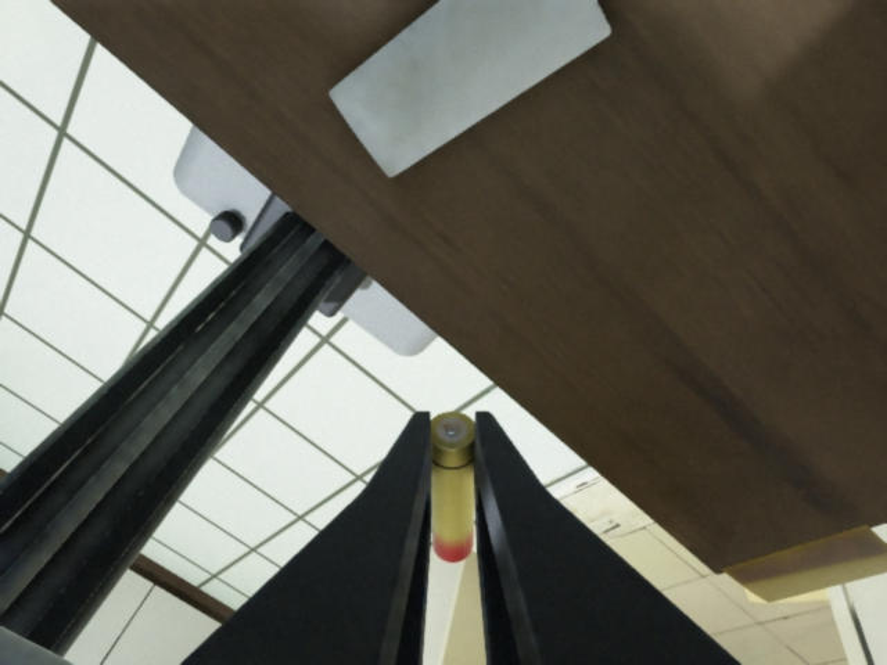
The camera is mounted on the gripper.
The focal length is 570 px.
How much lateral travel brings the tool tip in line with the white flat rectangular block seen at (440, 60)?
Left by 0.1 in.
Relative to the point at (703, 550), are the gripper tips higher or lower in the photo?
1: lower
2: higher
2
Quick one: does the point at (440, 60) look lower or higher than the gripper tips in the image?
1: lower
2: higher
2
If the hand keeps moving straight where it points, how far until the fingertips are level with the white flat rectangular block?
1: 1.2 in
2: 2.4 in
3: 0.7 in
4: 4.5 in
2
